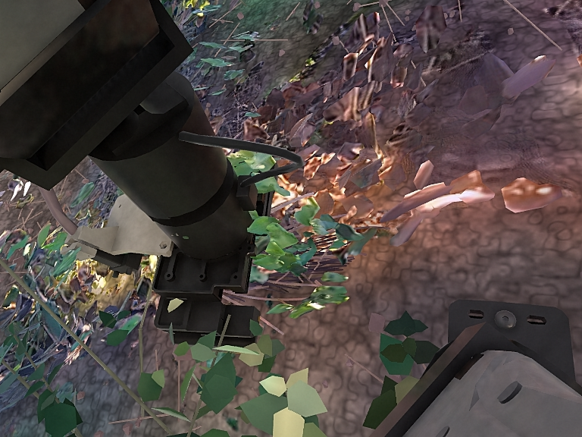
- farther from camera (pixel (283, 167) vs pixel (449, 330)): pixel (449, 330)
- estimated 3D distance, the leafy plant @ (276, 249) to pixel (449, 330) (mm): 133
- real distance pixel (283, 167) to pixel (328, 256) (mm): 159
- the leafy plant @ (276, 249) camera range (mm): 239
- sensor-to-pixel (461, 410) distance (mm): 83
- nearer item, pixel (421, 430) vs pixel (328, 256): pixel (421, 430)
